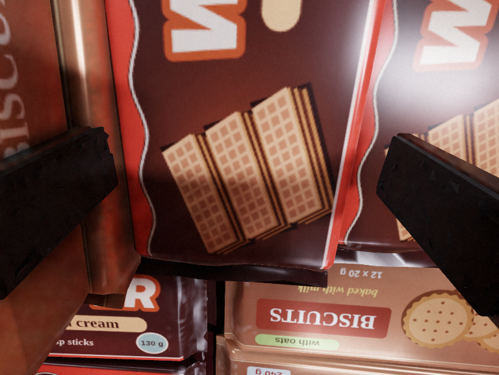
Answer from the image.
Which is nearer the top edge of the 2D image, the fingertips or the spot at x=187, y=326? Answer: the fingertips
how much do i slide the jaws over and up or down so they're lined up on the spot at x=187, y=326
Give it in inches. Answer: 1.5 left, 4.4 down
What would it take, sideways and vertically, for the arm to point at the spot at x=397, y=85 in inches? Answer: 2.2 right, 0.9 up
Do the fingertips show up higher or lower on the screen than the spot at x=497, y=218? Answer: higher
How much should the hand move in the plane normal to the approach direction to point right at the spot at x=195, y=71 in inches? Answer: 0.7 left, 1.1 up
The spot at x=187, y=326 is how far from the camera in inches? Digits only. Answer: 6.2
